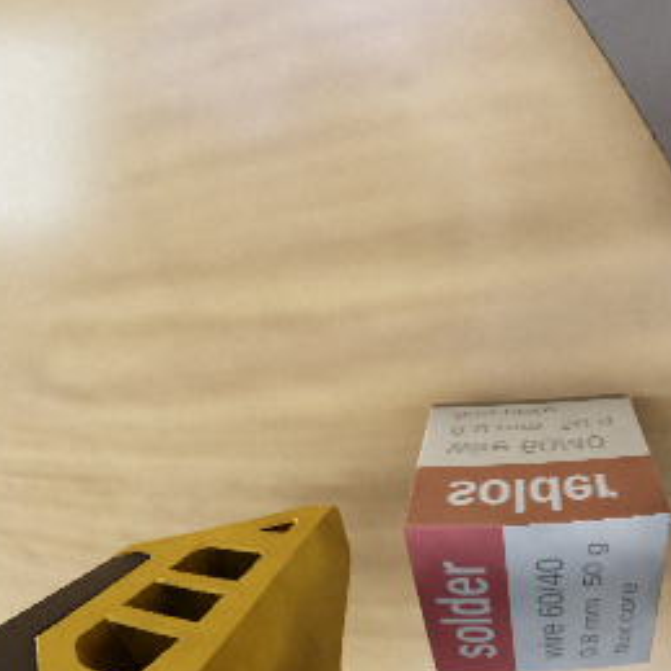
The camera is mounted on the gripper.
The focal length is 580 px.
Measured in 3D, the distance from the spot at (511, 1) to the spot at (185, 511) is 5 inches.
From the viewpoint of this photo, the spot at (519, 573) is 3 inches away.
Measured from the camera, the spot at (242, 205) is 4 inches away.
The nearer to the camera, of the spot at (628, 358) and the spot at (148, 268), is the spot at (628, 358).
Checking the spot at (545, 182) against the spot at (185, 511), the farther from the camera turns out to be the spot at (185, 511).
